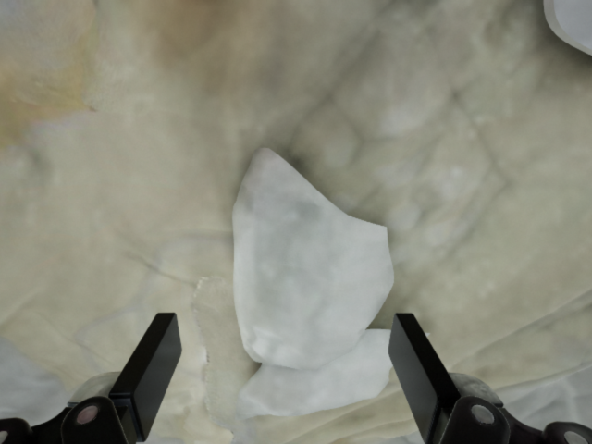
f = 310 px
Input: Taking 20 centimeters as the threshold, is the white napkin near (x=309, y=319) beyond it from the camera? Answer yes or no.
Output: no
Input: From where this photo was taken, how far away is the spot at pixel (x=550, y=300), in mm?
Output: That's 169 millimeters.
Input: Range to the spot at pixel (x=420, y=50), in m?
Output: Its depth is about 0.124 meters.
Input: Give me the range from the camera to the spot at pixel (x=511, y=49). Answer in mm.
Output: The depth is 137 millimeters.
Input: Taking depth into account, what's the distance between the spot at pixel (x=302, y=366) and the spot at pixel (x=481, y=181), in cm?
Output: 13.8 centimeters or so.
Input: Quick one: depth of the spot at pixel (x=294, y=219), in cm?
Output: Its depth is about 13.3 centimeters.
